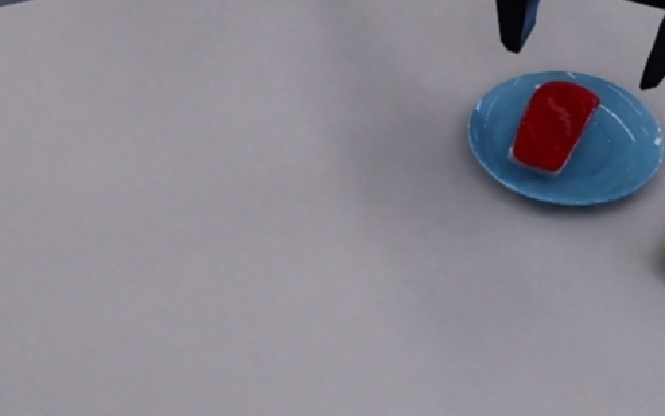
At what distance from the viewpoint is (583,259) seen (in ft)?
1.201

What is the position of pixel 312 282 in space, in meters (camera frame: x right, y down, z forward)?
(-0.009, 0.035, 0.363)

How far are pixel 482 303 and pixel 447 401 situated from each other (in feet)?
0.170

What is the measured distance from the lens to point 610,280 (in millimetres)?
358

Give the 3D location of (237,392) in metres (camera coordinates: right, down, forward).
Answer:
(-0.041, 0.079, 0.327)

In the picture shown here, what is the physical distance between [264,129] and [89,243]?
11.3 centimetres

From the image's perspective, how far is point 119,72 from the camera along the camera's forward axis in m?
0.466

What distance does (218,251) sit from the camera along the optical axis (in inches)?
14.82

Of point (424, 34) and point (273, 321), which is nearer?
point (273, 321)

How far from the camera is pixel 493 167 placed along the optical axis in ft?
1.303

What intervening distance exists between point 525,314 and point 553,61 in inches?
6.78

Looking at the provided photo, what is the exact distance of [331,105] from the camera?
1.442ft

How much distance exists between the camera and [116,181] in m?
0.409

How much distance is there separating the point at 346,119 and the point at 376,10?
0.319 ft

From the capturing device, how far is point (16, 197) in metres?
0.404

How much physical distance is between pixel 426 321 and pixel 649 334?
0.094 metres

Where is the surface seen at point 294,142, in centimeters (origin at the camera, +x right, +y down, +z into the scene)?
(-2.1, -3.5, 42.2)

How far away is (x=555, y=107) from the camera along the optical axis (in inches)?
15.27

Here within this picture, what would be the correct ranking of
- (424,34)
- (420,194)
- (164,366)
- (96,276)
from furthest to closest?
(424,34) > (420,194) > (96,276) > (164,366)

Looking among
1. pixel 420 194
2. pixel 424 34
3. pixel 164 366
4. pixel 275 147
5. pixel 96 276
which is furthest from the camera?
pixel 424 34

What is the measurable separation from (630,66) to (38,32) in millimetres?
356

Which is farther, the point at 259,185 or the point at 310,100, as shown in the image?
the point at 310,100
